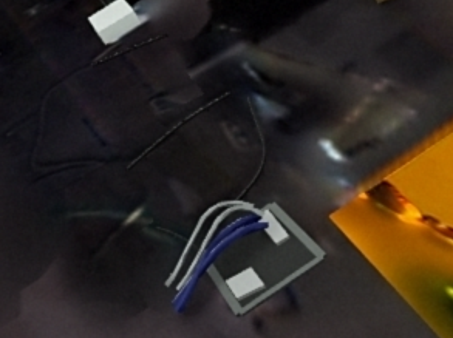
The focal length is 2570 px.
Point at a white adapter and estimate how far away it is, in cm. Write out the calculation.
Location: (122, 14)
Edges: (96, 32), (131, 9)
Size in the image = sqrt((131 - 96)**2 + (32 - 9)**2) = 42 px
True size ~ 7.9 cm
Depth = focal length * true size / size in the image = 2570 * 7.9 / 42 = 483.4 cm
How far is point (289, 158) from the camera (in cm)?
424.1
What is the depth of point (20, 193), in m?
4.496
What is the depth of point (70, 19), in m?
4.967
